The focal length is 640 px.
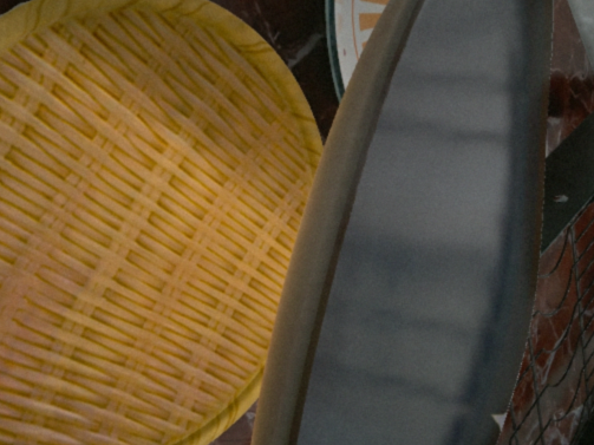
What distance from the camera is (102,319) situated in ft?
0.757

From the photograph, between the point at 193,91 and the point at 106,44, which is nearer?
the point at 106,44

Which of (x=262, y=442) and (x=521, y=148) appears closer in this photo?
(x=262, y=442)

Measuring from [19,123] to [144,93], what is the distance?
4.6 centimetres

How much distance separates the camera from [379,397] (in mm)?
141

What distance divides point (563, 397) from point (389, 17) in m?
0.594

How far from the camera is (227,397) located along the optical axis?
266 mm

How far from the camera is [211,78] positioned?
23.8cm

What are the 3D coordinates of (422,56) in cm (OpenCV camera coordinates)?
(2.6, -3.5, 13.4)

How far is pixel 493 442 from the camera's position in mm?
215

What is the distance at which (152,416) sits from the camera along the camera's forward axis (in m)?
0.245

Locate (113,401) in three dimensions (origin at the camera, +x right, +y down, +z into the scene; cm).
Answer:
(-6.8, 6.7, 23.5)

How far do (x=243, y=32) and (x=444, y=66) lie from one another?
10.5cm

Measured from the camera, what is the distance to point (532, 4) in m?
0.197

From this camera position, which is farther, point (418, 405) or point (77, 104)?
point (77, 104)

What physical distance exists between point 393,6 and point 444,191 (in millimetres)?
68

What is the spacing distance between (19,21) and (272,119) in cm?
10.7

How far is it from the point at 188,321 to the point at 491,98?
0.475ft

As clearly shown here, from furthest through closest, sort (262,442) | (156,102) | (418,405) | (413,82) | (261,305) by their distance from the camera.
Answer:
1. (261,305)
2. (156,102)
3. (418,405)
4. (413,82)
5. (262,442)

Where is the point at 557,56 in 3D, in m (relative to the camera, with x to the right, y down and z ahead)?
(0.192, -0.122, 0.469)

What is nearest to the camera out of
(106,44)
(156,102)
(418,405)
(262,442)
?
(262,442)

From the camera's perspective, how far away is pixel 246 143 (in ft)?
0.846

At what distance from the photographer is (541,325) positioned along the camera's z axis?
539 millimetres
